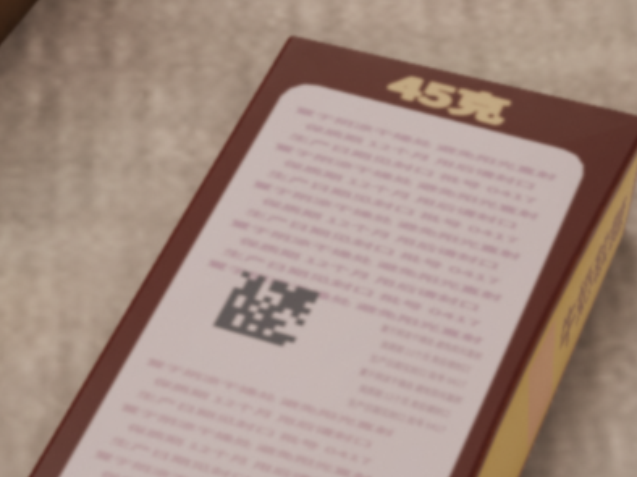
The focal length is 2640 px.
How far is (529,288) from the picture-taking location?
354 millimetres

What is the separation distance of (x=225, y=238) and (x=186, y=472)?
0.042 metres

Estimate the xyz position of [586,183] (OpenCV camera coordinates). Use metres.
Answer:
(0.037, -0.008, 0.369)

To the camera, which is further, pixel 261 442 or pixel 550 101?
pixel 550 101

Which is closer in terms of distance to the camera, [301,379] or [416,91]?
[301,379]

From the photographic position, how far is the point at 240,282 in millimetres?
353

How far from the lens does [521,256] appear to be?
0.358 metres

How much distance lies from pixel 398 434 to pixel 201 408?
2.5cm

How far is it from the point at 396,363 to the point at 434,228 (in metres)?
0.026

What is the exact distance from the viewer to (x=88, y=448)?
332 millimetres

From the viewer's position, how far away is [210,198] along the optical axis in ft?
1.197

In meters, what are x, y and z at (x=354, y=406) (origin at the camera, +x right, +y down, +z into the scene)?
(0.005, 0.022, 0.338)

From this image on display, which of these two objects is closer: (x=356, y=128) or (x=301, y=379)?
(x=301, y=379)

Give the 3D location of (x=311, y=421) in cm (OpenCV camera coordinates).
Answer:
(-0.1, 2.3, 33.6)

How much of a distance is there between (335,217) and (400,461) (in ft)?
0.147

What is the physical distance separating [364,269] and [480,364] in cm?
2.3

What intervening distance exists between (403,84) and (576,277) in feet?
0.137

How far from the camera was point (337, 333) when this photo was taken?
34.7 centimetres

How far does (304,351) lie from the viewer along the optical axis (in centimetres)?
34.5

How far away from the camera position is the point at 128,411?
337mm

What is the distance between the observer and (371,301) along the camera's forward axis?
13.84 inches
